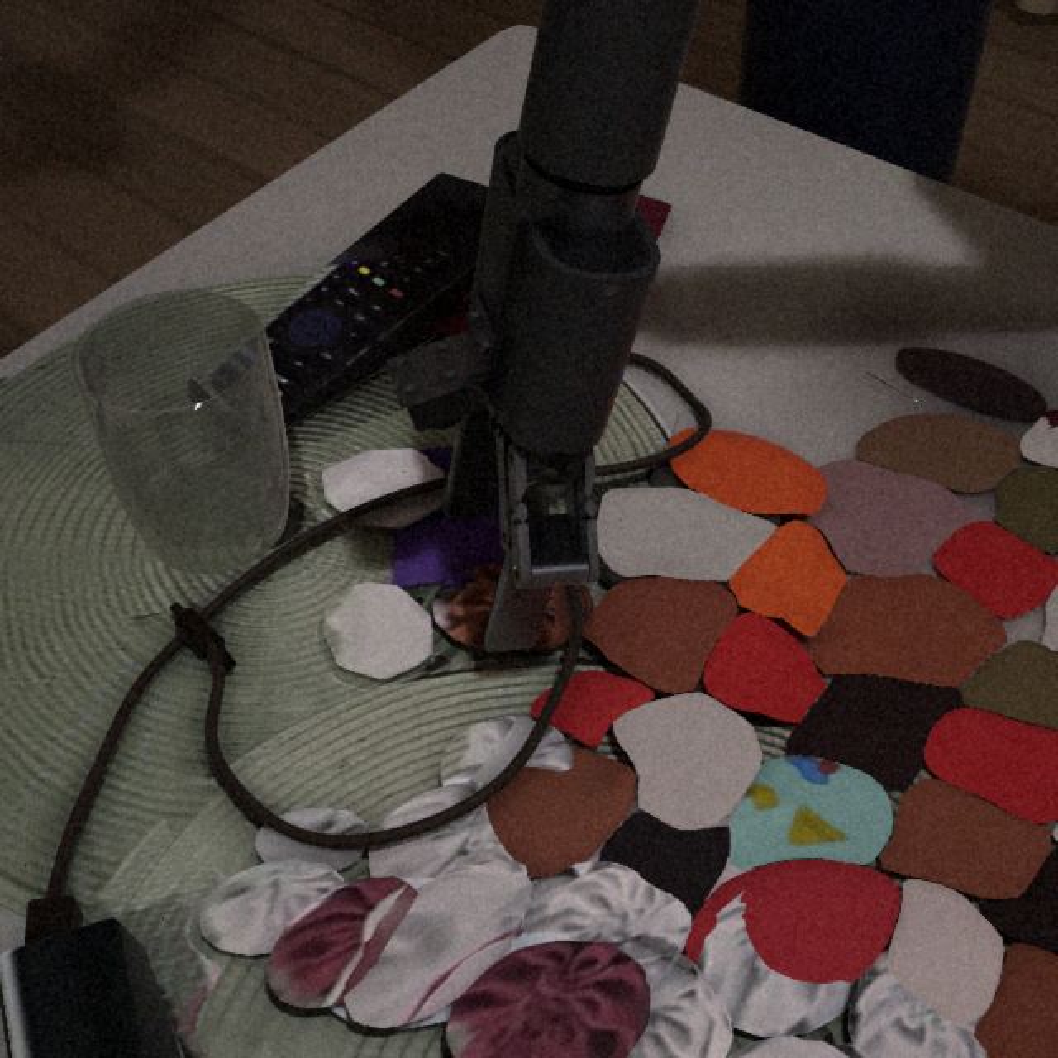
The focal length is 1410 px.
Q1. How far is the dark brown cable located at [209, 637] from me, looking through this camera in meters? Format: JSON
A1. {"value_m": 0.620}

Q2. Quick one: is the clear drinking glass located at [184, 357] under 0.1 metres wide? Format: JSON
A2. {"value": true}

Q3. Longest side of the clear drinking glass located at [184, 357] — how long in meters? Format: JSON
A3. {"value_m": 0.130}

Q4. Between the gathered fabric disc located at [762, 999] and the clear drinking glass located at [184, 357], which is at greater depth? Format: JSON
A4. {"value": "clear drinking glass"}

